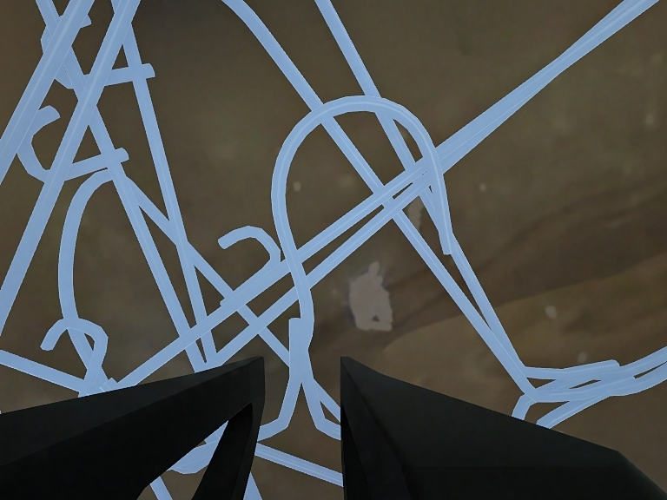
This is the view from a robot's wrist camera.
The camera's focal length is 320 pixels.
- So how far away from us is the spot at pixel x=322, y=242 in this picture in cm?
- 11.1 cm
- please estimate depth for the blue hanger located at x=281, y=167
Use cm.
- 10.2 cm
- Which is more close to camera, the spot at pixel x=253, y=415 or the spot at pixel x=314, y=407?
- the spot at pixel x=253, y=415
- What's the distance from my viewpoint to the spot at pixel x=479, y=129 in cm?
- 10.7 cm
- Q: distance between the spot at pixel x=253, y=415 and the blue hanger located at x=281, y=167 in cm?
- 7.1 cm
